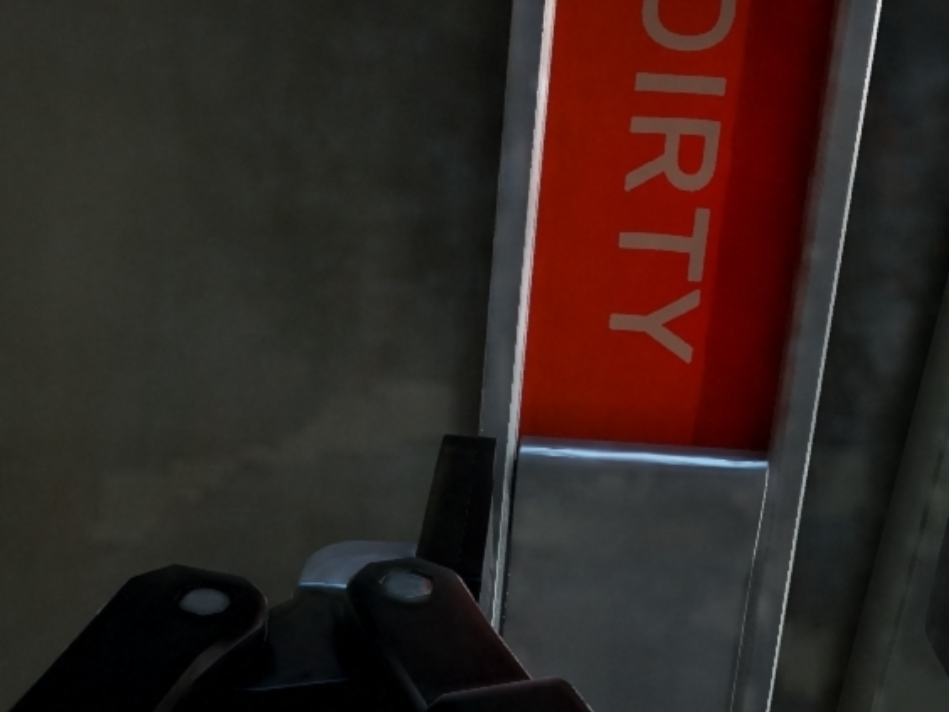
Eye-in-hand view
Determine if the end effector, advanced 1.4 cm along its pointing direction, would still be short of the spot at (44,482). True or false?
True
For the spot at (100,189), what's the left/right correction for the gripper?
Left 8.9 cm
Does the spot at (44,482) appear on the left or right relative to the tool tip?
Left
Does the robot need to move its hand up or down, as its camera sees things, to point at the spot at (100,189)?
Up
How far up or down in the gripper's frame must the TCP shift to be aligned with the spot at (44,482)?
Down 1.0 cm
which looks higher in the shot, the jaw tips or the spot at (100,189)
The spot at (100,189)
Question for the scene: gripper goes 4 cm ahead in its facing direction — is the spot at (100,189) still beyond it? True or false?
False
